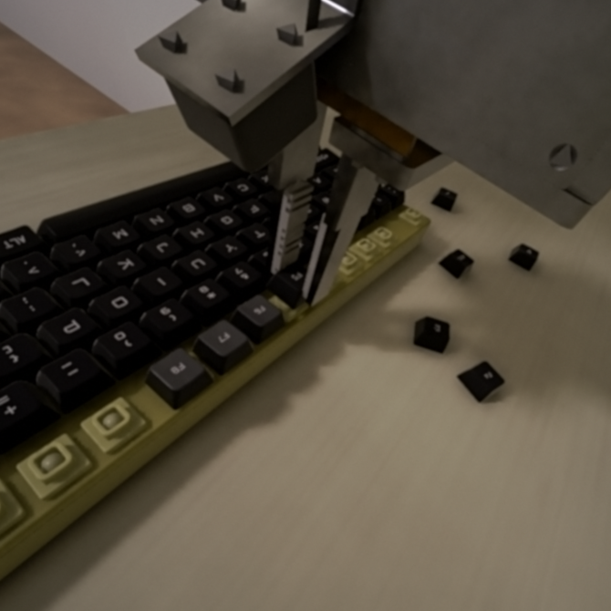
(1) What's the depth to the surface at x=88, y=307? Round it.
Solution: Around 6 inches.
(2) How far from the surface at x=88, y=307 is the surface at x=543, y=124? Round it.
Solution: Around 6 inches.
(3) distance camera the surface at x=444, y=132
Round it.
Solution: Around 3 inches.
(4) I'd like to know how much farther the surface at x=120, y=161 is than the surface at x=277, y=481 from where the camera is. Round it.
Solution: Around 5 inches.
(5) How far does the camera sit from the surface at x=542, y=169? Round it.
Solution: Around 3 inches.
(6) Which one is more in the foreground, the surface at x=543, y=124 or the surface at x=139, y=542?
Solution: The surface at x=543, y=124.
